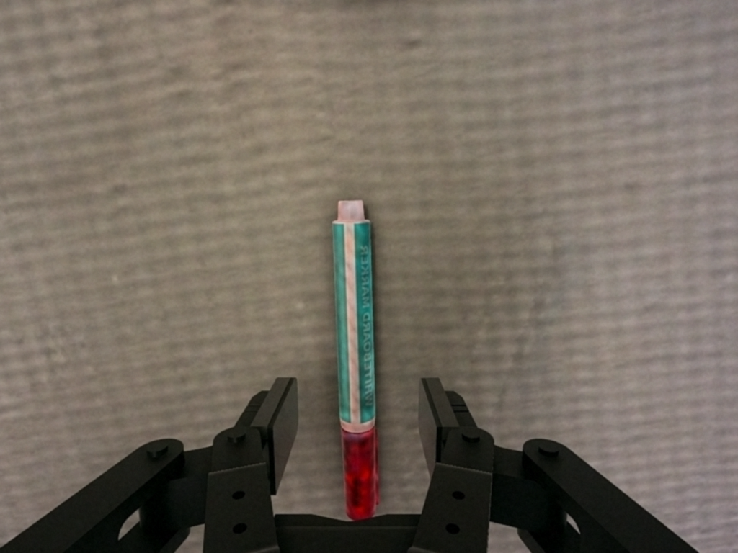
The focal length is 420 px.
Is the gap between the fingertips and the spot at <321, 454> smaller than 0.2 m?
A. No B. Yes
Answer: B
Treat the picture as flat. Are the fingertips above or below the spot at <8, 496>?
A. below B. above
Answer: B
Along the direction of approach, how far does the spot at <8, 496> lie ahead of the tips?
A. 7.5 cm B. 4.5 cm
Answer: B
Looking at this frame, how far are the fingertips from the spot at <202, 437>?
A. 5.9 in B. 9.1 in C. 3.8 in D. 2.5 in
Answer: C
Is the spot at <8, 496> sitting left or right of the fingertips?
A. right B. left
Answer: B
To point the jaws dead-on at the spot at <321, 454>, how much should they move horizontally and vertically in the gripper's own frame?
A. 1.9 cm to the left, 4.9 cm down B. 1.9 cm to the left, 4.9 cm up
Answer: A
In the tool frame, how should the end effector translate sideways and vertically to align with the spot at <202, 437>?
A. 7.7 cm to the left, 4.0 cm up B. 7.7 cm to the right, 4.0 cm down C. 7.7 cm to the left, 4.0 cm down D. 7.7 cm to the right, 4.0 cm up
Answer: C
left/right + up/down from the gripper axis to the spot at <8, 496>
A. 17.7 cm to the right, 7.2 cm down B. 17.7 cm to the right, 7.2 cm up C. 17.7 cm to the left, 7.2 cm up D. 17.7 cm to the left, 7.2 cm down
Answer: D
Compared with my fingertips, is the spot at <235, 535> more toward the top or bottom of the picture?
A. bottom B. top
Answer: A
